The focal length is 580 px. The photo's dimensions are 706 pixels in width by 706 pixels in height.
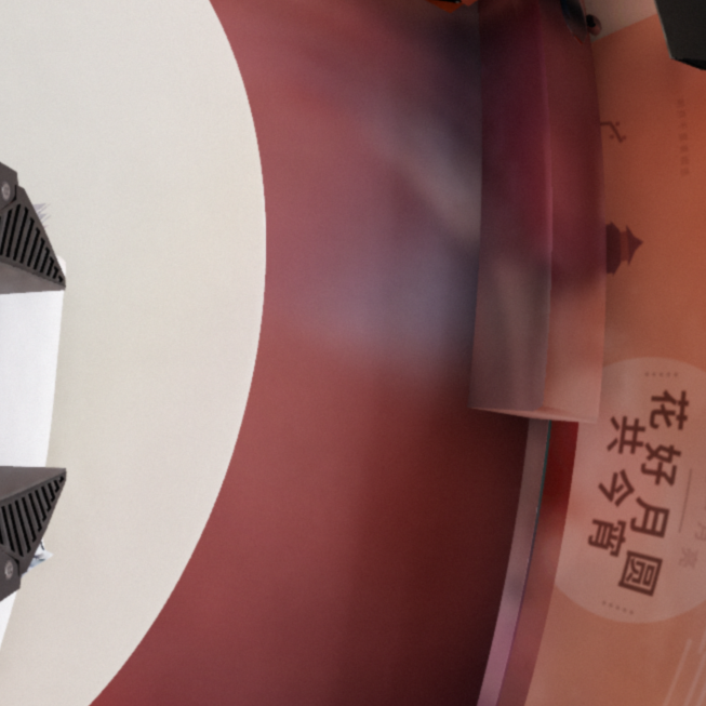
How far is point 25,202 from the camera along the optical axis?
148 mm

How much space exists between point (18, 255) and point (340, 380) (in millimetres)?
1048

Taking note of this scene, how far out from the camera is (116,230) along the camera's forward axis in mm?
310

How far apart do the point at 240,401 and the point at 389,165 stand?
3.465 feet

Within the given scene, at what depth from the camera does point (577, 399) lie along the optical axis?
1.23 meters

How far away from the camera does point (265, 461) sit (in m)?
1.09

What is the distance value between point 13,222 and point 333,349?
1042 millimetres

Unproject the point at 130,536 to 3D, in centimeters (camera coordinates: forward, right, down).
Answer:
(30.4, -12.6, 10.4)

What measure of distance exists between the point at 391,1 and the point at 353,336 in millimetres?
895

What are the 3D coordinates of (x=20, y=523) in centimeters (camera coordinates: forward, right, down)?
(14.3, -9.5, 4.8)

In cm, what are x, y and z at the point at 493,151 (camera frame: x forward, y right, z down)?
(138.6, 35.9, -50.3)

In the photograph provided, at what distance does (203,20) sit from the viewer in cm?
34.4

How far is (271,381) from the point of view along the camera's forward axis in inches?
43.68

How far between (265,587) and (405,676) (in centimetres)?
47.5

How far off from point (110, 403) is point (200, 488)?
2.88 inches

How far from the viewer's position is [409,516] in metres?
1.27

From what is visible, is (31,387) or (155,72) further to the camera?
(155,72)

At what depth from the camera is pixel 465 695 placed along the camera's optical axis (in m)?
1.36

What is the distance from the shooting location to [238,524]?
1059mm
